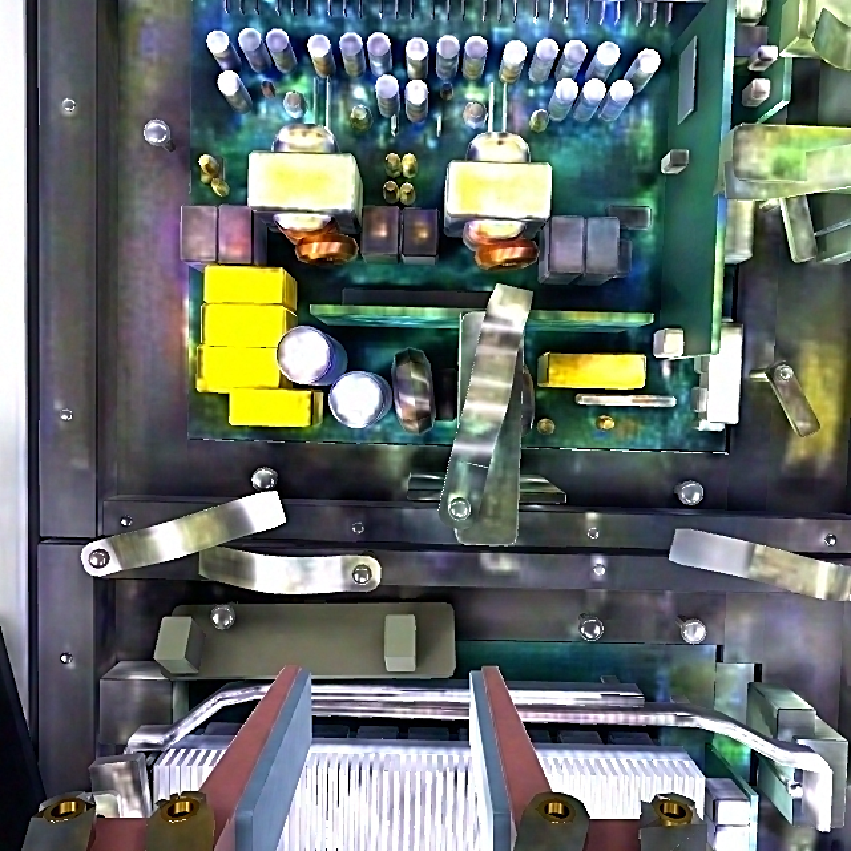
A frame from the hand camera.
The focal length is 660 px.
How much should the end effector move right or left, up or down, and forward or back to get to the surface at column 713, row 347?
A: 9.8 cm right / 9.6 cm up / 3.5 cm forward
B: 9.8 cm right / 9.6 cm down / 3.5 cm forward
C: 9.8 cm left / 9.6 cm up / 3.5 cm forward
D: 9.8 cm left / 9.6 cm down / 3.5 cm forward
A: 9.8 cm right / 9.6 cm up / 3.5 cm forward
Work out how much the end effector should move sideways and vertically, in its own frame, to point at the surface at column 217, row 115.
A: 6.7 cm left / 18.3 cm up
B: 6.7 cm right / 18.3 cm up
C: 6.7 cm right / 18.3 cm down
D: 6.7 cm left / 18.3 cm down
A: 6.7 cm left / 18.3 cm up
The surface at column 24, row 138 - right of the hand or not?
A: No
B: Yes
A: No
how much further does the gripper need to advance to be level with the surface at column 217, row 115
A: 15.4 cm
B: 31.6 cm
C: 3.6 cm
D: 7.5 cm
D: 7.5 cm
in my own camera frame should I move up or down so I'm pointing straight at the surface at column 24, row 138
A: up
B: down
A: up
